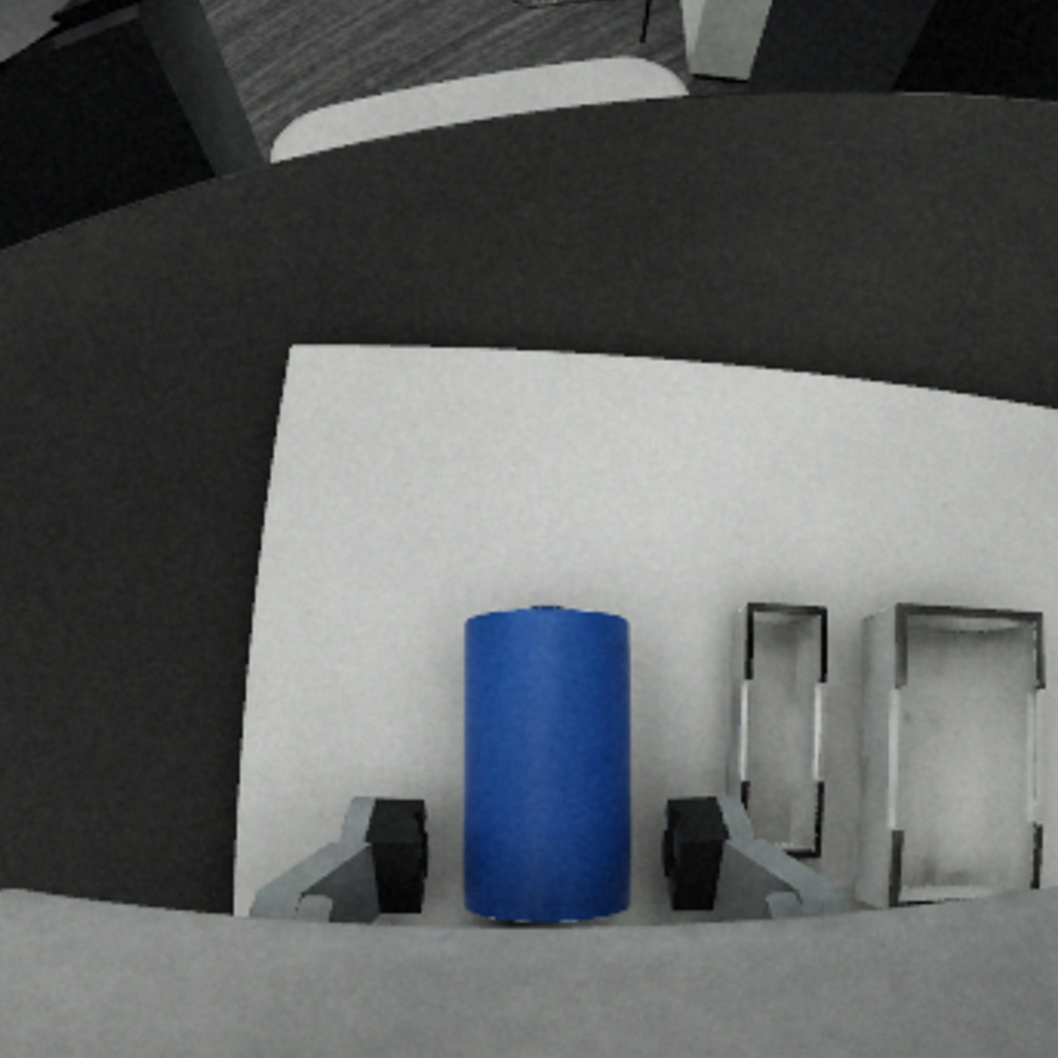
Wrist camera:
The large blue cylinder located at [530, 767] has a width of 32 mm.
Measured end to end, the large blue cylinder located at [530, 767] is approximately 58 mm.
